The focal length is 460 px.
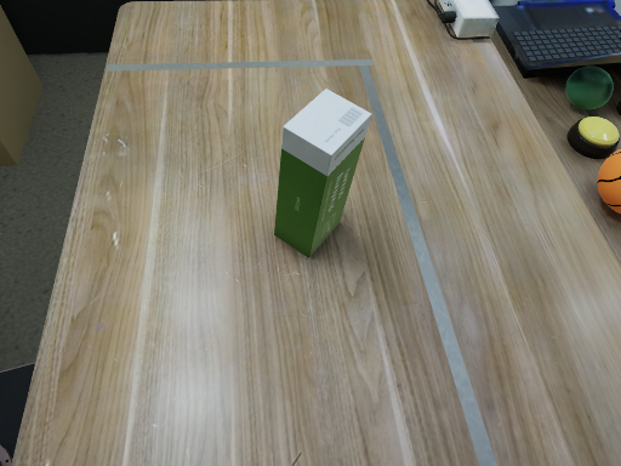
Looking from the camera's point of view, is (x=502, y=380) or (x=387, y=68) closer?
(x=502, y=380)

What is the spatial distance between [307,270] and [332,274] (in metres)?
0.033

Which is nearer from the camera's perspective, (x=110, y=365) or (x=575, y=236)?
(x=110, y=365)

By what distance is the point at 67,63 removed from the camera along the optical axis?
2.183 m

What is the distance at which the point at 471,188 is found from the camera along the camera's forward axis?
68.4cm

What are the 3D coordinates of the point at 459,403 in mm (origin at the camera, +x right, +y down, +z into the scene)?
(163, 187, 504)

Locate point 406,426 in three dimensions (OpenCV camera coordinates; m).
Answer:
(0.103, 0.206, 0.488)

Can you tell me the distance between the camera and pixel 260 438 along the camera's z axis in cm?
47.5

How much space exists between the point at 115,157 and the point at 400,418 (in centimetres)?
53.7

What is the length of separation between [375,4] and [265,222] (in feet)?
2.000

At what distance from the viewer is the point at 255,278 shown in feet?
1.909

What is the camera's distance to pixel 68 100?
6.688 feet

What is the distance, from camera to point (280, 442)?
1.555 feet

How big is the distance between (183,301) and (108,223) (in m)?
0.164

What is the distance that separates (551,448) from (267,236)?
40.7cm

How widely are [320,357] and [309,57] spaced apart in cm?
57.0

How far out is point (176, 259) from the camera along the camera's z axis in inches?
23.35

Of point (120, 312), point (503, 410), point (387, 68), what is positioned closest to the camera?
point (503, 410)

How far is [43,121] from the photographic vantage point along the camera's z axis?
195.3cm

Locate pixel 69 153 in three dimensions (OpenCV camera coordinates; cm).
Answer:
(-97.5, -32.2, 185.7)

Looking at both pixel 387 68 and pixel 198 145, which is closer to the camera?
pixel 198 145

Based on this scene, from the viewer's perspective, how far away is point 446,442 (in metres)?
0.481

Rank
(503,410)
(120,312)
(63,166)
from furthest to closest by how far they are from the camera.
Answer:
(63,166) > (120,312) > (503,410)
